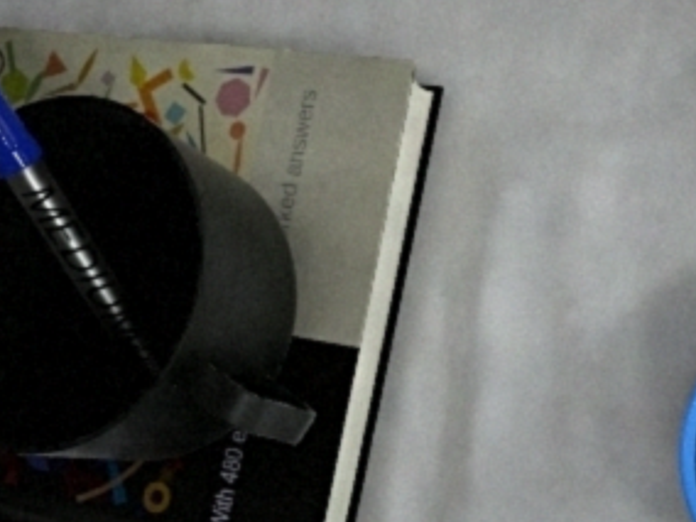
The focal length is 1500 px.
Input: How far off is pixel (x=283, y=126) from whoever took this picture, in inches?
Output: It's about 23.3 inches away.
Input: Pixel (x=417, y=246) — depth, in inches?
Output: I'd estimate 23.3 inches.
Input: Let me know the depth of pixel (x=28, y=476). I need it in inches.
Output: Around 24.1 inches.
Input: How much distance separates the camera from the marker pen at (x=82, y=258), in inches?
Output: Its depth is about 21.3 inches.
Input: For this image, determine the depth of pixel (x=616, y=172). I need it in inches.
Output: Depth: 21.9 inches.
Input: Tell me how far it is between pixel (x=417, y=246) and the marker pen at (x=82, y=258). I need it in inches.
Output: About 5.3 inches, straight-line.
